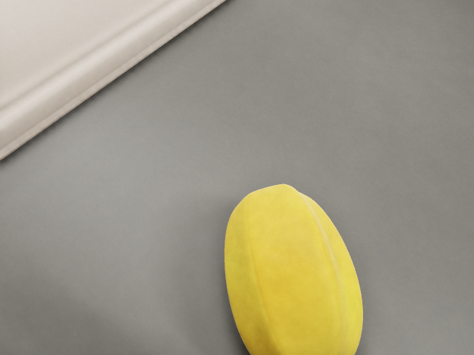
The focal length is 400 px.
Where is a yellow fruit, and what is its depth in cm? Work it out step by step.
Pixel: (277, 231)
Endpoints: (231, 309), (355, 272)
Size in pixels = √((355 - 231)² + (309 - 272)²) = 129 px
Real size ≈ 5.2 cm
Depth = focal length · real size / size in pixels = 400 · 5.2 / 129 = 16.1 cm
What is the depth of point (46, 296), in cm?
17.4
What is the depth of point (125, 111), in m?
0.226
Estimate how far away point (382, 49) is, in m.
0.286
